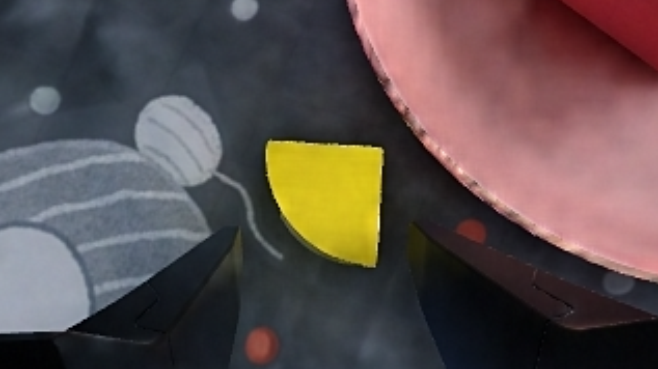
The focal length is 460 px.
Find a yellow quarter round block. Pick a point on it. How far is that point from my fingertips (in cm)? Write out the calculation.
Where the fingertips would meet: at (325, 244), depth ≈ 11.3 cm
Yellow quarter round block: at (320, 191), depth ≈ 11.0 cm
Ahead = object depth − fingertip depth = 11.0 − 11.3 = -0.3 cm
Right of the fingertips ≈ -0.1 cm
Down from the fingertips ≈ -1.3 cm
Distance = √(ahead² + right² + down²) = √((-0.3)² + (-0.1)² + (-1.3)²) = 1.3 cm
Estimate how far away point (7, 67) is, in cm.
14.3
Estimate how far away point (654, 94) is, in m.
0.141
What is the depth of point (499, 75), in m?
0.141
